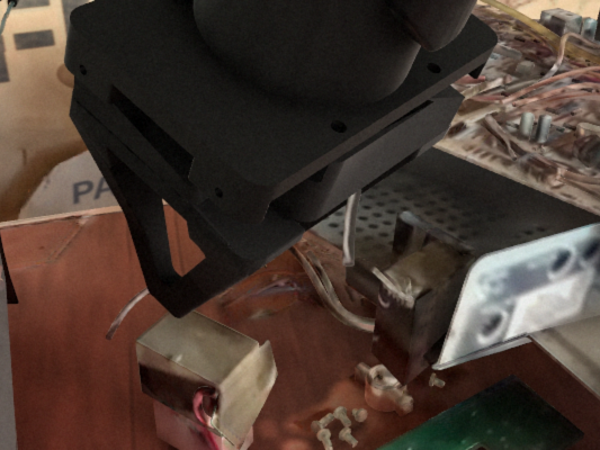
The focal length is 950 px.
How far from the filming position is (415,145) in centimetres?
26.2

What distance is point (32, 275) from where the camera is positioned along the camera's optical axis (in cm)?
47.2

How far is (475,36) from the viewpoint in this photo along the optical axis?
25.9 centimetres

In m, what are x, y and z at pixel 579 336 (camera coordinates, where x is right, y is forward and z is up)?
(0.097, 0.329, -0.039)

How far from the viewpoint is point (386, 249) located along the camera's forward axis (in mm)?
376

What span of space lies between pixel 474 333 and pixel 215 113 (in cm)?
14.2

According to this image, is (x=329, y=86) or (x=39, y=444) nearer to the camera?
(x=329, y=86)

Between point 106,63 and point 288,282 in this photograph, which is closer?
point 106,63

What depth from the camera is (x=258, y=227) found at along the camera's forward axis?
0.231 metres

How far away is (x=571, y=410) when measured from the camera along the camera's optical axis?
0.383m

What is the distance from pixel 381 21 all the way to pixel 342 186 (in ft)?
0.153

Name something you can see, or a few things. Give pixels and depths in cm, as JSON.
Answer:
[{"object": "small beige transformer", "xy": [225, 379], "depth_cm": 32.5}]

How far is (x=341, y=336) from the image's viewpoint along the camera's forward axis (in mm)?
427

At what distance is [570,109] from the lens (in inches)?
15.38

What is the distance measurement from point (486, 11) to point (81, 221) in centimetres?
24.6

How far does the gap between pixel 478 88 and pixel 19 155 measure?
0.375m

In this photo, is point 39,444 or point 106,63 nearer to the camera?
point 106,63

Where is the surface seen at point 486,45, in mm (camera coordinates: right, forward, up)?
(51, 257, 49)
